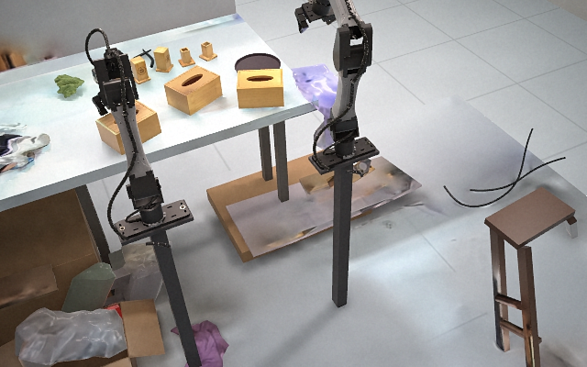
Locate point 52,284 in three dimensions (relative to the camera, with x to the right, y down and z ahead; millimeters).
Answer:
(-841, 354, 2063)

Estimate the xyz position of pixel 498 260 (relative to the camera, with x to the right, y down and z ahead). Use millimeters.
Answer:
(730, 273, 2101)

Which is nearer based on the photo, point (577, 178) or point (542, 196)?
point (542, 196)

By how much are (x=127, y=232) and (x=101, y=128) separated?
0.45m

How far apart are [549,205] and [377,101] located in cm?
149.3

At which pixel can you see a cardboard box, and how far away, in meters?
[20,291], 2.047 meters

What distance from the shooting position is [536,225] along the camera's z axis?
2035mm

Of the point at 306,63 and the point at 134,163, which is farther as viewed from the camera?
the point at 306,63

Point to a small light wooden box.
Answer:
(186, 61)

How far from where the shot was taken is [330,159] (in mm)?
1832

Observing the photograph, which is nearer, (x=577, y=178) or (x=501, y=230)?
(x=501, y=230)

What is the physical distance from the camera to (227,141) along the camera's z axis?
319.0cm

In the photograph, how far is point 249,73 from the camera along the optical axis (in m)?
2.09

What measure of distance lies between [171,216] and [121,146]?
36.7 centimetres

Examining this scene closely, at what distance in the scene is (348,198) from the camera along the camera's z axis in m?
1.97

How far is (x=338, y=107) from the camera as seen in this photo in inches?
67.61

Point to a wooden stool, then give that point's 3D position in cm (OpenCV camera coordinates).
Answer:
(515, 220), at (77.4, 12.9, 205.5)

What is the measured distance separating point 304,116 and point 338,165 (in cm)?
155.2

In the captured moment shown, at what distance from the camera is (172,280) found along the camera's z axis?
6.001ft

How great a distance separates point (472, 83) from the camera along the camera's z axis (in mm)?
3524
